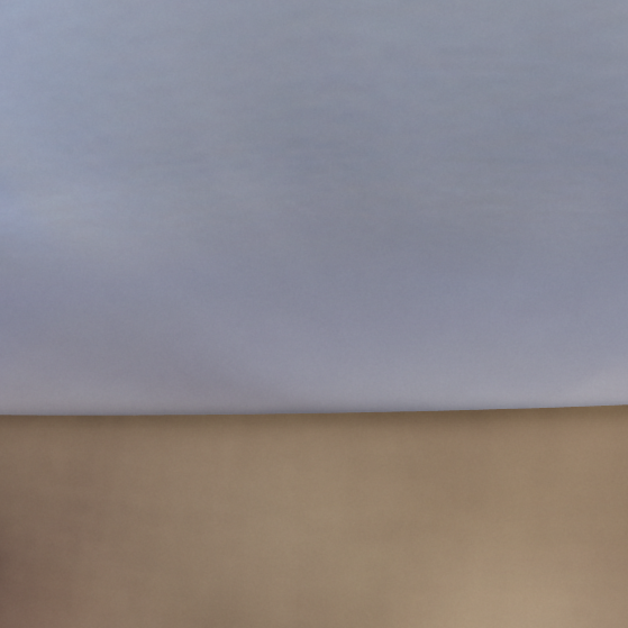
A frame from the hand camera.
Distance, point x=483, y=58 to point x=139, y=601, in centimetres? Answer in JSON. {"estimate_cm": 22.7}
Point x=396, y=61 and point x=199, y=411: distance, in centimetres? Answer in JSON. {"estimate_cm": 19.0}
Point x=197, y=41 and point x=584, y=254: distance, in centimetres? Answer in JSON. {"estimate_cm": 7.6}
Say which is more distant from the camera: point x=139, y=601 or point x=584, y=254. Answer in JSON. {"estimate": "point x=139, y=601"}
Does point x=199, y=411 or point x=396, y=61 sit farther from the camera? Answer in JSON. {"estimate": "point x=199, y=411"}
